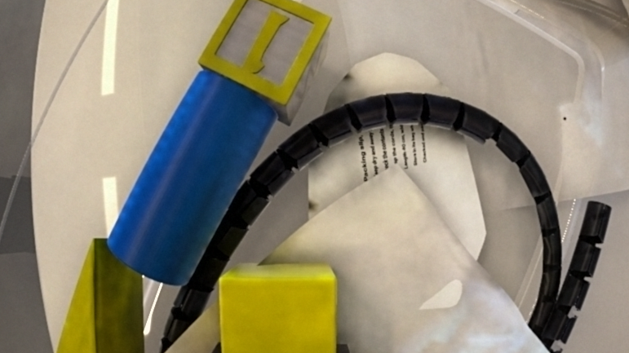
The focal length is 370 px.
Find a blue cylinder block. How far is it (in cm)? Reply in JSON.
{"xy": [182, 217], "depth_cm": 9.6}
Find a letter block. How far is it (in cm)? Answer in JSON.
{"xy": [249, 37], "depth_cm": 10.2}
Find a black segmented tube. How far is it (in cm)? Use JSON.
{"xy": [296, 148], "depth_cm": 11.5}
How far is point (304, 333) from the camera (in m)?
0.086
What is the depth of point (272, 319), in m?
0.087
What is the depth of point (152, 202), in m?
0.095
